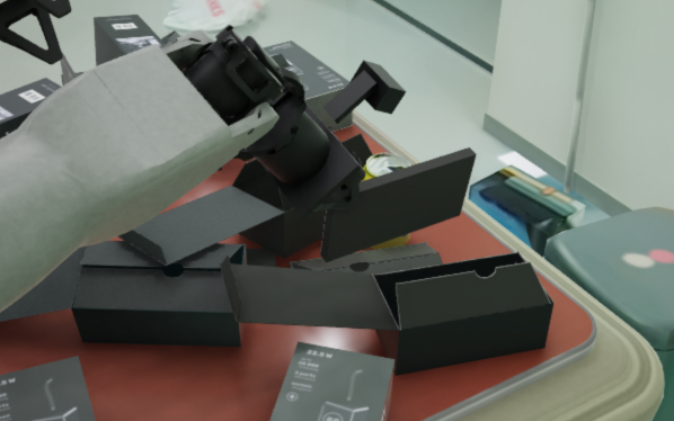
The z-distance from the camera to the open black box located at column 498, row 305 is 0.998 meters.
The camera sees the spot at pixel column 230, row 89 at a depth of 0.704 meters.
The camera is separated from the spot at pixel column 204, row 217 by 1.092 meters.
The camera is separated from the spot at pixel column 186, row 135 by 0.651 meters.
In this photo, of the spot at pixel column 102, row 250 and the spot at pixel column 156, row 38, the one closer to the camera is the spot at pixel column 102, row 250.
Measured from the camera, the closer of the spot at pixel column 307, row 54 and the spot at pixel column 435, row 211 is the spot at pixel column 435, row 211.
